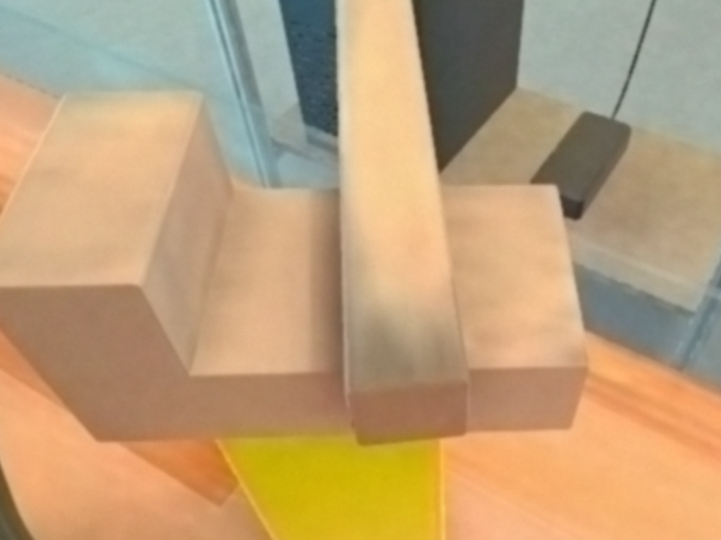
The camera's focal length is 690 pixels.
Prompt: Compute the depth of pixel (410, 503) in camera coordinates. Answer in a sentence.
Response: From where the picture was taken, pixel (410, 503) is about 4.0in away.

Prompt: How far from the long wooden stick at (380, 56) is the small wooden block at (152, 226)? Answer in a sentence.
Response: distance from the small wooden block at (152, 226) to the long wooden stick at (380, 56) is roughly 1.5in

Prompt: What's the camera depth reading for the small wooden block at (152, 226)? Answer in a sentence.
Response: Measured from the camera, the small wooden block at (152, 226) is 2.6in away.

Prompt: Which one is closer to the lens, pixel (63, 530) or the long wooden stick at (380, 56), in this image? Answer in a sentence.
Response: Weighing pixel (63, 530) against the long wooden stick at (380, 56) for camera distance, the nearer is the long wooden stick at (380, 56).

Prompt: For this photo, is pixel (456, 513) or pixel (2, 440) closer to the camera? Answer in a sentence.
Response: From the camera's viewpoint, the closer of pixel (456, 513) and pixel (2, 440) is pixel (456, 513).

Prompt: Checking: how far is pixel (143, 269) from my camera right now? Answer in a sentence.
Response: The distance from the camera to pixel (143, 269) is 2.5in.

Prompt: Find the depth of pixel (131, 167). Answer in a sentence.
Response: Along the camera's viewing axis, pixel (131, 167) is 2.9in out.

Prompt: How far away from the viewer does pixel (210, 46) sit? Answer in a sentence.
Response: The camera sees pixel (210, 46) at a depth of 50.9in.

